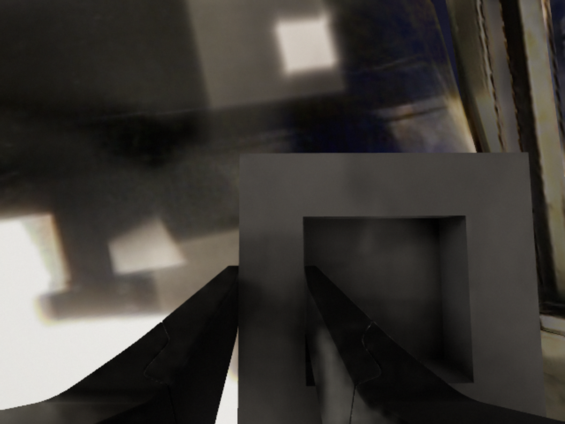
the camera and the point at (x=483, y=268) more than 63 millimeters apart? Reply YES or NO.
YES
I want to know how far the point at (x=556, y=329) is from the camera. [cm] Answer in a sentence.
The point at (x=556, y=329) appears at a camera distance of 31.6 centimeters.
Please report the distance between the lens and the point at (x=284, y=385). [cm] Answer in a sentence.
The camera is separated from the point at (x=284, y=385) by 8.7 centimeters.
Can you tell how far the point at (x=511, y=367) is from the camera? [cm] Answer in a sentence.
The distance between the lens and the point at (x=511, y=367) is 8.6 centimeters.
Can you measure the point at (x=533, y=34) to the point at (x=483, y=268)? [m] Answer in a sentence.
The distance of the point at (x=533, y=34) from the point at (x=483, y=268) is about 0.347 meters.
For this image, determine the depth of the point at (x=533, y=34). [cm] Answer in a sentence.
The distance from the camera to the point at (x=533, y=34) is 29.7 centimeters.
